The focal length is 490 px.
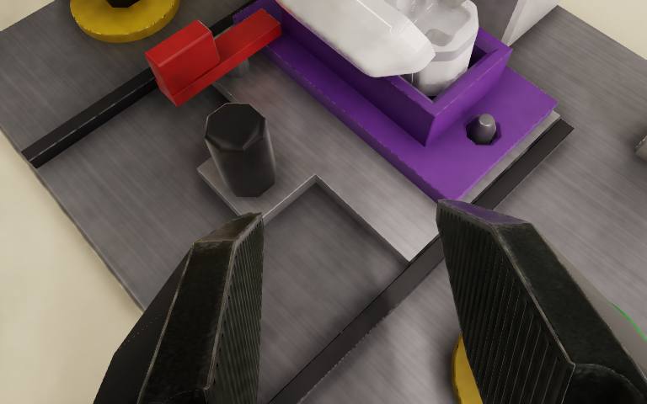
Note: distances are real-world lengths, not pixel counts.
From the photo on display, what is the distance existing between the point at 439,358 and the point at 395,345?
12mm

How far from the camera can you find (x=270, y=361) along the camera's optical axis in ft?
0.444

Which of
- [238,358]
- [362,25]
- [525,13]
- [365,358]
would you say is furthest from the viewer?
[525,13]

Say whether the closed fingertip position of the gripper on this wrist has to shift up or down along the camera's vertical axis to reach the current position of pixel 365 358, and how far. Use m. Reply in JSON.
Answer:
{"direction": "down", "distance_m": 0.039}

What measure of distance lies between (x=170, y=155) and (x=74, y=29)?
0.073 m

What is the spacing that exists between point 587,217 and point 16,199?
202mm

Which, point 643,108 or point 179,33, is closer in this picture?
point 179,33

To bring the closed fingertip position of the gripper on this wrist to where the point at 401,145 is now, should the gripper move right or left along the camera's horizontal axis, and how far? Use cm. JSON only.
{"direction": "right", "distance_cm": 1.9}

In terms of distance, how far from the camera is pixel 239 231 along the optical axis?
7.8 centimetres

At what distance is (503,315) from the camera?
0.069m

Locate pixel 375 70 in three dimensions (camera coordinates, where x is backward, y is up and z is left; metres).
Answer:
(-0.119, 0.032, -0.013)

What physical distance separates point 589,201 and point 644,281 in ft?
0.092

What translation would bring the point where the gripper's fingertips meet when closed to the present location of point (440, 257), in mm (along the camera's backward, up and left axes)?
(-41, -12, -29)

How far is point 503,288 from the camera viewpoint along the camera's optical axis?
6.8 centimetres

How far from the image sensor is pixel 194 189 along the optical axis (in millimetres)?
159

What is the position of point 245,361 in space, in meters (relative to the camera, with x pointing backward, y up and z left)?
(-0.071, -0.023, 0.011)

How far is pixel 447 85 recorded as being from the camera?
14.4 cm

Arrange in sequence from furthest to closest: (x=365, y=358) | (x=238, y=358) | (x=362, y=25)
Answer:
(x=365, y=358) > (x=362, y=25) > (x=238, y=358)

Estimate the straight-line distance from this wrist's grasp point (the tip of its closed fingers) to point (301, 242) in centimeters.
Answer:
5.1

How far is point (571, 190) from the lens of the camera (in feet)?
0.513

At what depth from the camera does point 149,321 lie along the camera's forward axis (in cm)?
6.1

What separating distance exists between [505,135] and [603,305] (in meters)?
0.098

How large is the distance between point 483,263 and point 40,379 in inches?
5.92

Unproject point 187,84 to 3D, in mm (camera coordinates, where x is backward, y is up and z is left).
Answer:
(-154, 37, 43)

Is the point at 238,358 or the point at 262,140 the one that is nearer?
the point at 238,358

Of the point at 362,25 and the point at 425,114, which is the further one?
the point at 425,114

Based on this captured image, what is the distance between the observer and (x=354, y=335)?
0.133 meters
